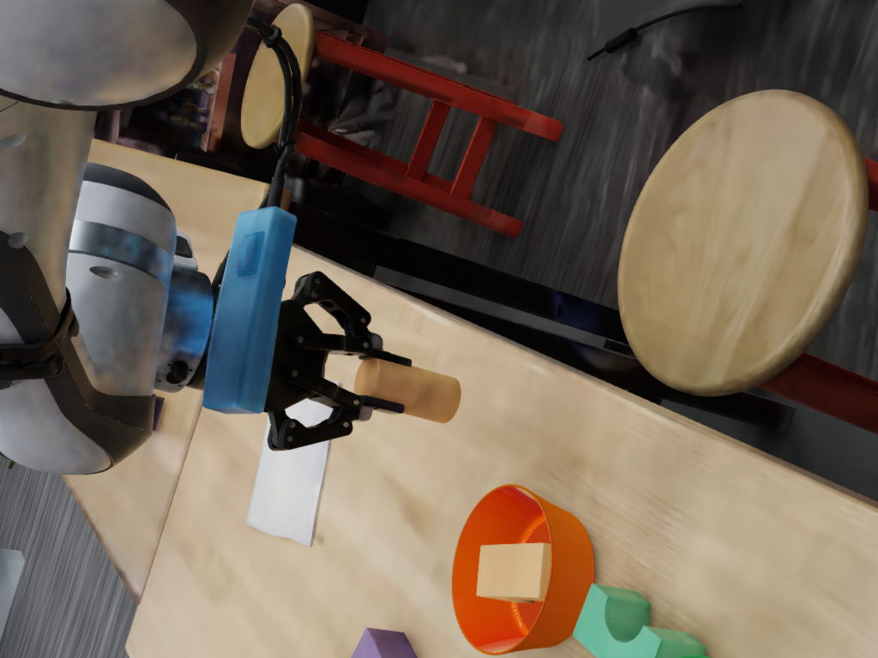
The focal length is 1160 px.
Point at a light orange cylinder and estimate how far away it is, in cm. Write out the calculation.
Pixel: (406, 387)
Endpoints: (355, 376), (459, 403)
Span in pixels = sqrt((459 - 355)^2 + (403 - 376)^2) = 107 px
Actual span: about 8.4 cm
Depth = focal length * actual span / span in pixels = 1160 * 8.4 / 107 = 91.1 cm
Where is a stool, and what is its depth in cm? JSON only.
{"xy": [421, 188], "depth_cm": 273.4}
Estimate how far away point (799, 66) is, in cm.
218.1
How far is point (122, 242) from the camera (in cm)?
66.2
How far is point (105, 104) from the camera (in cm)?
33.6
